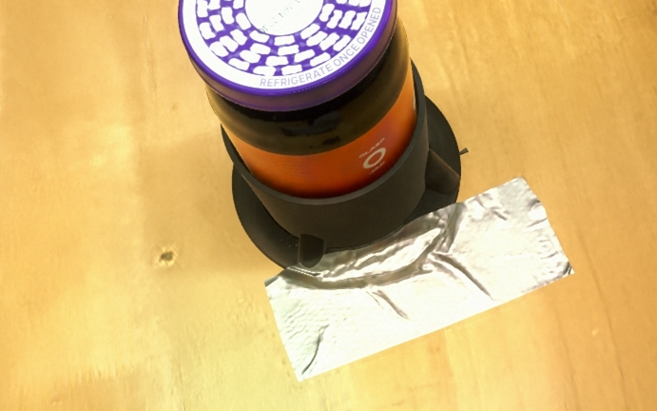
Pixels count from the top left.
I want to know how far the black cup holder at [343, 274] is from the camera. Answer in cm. about 33.7 centimetres
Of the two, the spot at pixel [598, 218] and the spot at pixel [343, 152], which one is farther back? the spot at pixel [598, 218]
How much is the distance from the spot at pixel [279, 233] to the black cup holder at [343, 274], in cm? about 3.4 centimetres
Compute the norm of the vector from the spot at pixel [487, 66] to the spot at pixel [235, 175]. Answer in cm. about 12.9 centimetres
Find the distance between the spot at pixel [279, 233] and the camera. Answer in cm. about 34.4 centimetres
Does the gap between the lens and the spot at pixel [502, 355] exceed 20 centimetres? yes
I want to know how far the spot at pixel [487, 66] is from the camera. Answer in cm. about 36.7 centimetres
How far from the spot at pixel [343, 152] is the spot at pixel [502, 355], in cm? about 12.2 centimetres
